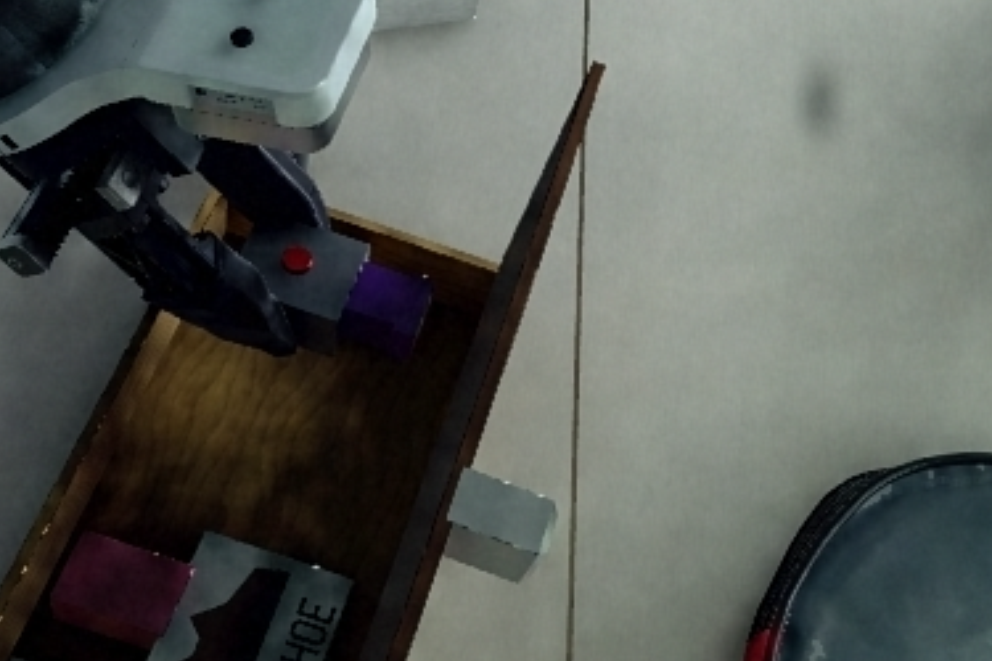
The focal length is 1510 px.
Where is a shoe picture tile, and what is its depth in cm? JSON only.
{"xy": [249, 630], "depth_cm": 42.7}
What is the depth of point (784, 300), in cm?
55.5
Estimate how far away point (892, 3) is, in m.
0.66
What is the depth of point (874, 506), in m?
0.49
